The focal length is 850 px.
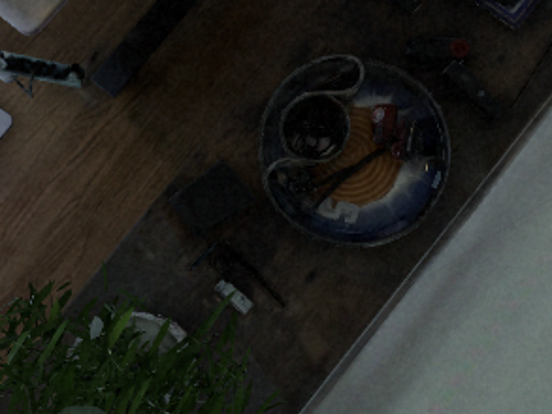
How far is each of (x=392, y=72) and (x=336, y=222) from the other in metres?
0.239

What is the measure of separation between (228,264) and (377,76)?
0.358 metres

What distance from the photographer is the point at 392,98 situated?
1.281 m

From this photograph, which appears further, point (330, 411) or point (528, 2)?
point (528, 2)

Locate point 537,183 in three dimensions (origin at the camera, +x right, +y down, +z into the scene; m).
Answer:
(0.291, -0.027, 0.978)

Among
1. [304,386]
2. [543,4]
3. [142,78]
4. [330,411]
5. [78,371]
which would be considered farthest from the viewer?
[142,78]

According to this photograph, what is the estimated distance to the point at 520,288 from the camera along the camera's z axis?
0.723 m

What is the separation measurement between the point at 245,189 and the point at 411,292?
278mm

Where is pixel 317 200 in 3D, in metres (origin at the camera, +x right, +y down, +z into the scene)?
(0.060, -0.010, 1.257)

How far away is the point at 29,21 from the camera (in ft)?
4.247

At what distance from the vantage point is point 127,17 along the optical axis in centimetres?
207.8

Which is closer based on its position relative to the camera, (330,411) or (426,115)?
(330,411)

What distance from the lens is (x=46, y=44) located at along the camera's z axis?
2.061 meters

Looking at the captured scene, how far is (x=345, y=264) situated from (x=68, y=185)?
3.199 feet

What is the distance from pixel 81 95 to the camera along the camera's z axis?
2048 millimetres

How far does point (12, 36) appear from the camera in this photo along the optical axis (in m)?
2.060

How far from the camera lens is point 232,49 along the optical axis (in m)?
2.078
